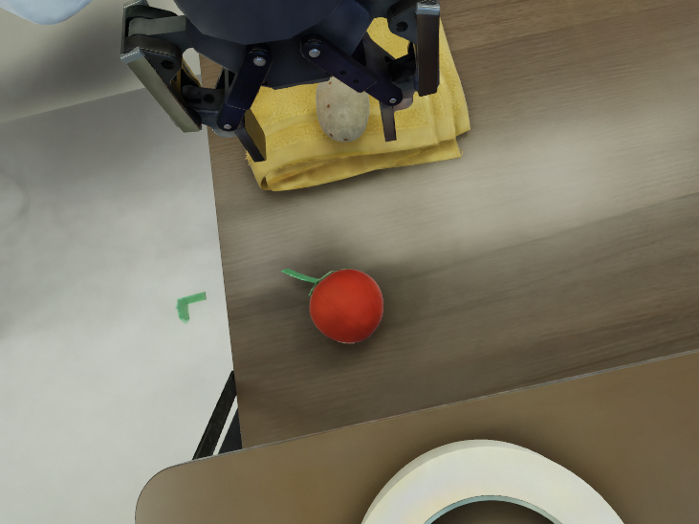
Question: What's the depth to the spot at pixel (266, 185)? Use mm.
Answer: 383

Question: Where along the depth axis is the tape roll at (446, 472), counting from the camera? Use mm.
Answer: 170

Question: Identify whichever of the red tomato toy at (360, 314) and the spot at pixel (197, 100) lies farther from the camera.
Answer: red tomato toy at (360, 314)

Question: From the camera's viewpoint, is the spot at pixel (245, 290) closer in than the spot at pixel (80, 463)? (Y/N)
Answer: Y

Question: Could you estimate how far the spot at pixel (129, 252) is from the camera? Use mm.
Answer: 1208

